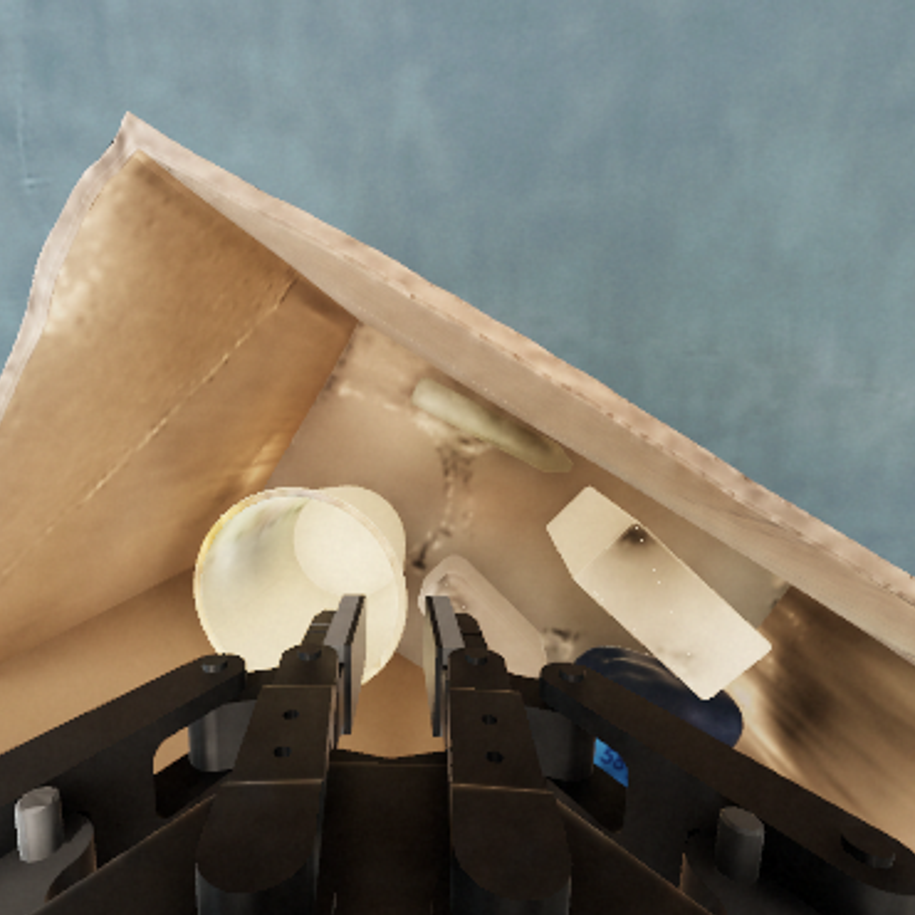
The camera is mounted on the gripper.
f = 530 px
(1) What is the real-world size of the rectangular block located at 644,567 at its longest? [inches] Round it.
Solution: 3
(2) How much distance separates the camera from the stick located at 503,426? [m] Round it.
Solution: 0.22
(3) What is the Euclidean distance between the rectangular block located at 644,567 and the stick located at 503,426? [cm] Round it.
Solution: 8
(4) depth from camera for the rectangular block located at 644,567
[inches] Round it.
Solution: 6
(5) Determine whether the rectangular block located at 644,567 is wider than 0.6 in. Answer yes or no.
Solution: yes
